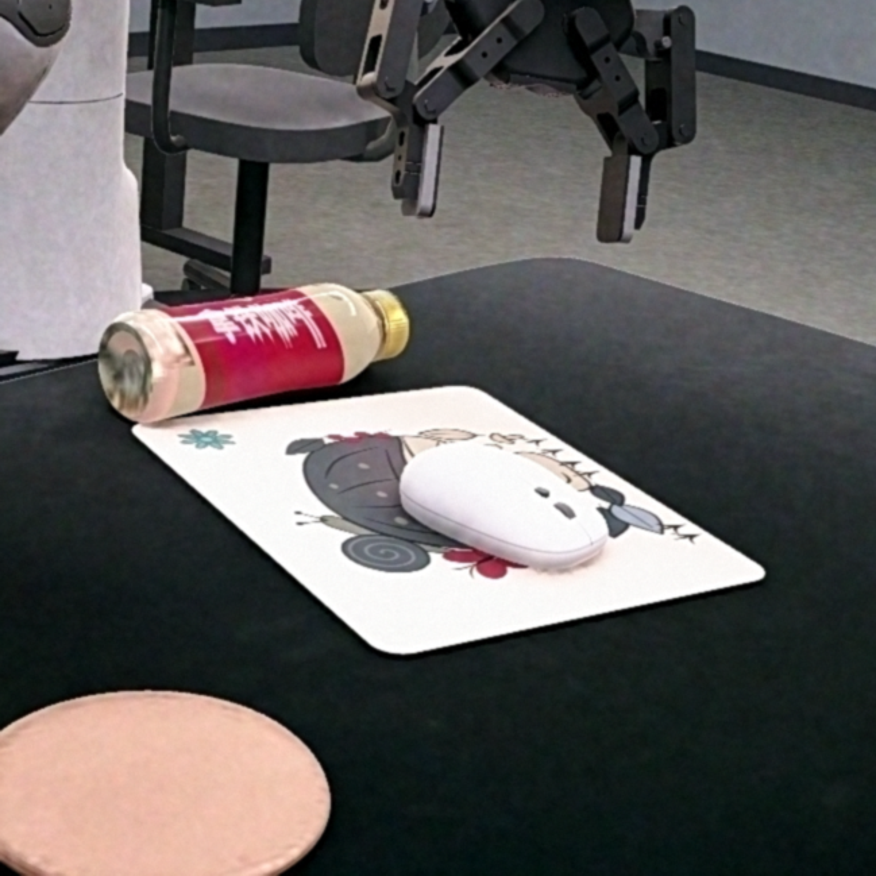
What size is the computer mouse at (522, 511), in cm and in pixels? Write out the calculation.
Actual size ≈ 10.0 cm
Opposite edges: (406, 465), (604, 544)
Size in pixels = sqrt((604 - 406)^2 + (544 - 465)^2) = 213 px
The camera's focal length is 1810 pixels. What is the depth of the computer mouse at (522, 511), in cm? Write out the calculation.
Depth = focal length * actual size / size in pixels = 1810 * 10.0 / 213 = 85.0 cm
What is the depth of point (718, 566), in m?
0.835
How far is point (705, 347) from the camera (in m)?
1.163
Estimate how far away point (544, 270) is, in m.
1.293
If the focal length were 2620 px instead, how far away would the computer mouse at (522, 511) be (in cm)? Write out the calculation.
Depth = focal length * actual size / size in pixels = 2620 * 10.0 / 213 = 123.0 cm
